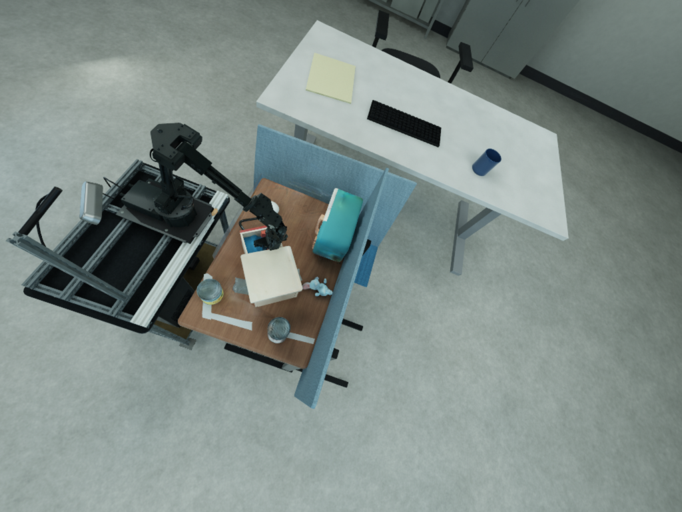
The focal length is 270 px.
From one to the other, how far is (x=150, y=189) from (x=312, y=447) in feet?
4.21

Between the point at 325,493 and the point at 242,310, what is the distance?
1.02m

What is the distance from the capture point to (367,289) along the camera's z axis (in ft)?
5.53

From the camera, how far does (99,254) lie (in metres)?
0.79

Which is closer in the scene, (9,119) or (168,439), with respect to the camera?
(168,439)

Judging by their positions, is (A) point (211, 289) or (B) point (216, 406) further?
(B) point (216, 406)

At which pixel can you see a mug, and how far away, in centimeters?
(479,165), 121.8 centimeters

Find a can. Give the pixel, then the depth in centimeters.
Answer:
[212,294], 77.6 centimeters

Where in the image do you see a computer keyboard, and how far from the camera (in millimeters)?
(410, 125), 1256 millimeters

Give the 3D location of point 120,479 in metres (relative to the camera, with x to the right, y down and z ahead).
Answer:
(-0.884, 0.895, 1.088)

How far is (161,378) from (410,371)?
4.147ft

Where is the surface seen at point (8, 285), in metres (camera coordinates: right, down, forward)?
(-1.537, 0.137, 1.251)

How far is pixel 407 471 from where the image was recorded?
134.2cm

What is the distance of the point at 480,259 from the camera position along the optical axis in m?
2.00

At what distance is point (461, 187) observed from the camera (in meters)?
1.20

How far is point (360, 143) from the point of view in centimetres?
115.6

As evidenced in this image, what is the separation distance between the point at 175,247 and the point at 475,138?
1428 mm

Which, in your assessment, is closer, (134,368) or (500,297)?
(134,368)

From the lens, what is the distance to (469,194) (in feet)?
3.91

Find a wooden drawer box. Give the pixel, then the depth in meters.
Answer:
(281, 278), 0.792 meters

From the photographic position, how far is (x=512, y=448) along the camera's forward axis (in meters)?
1.51
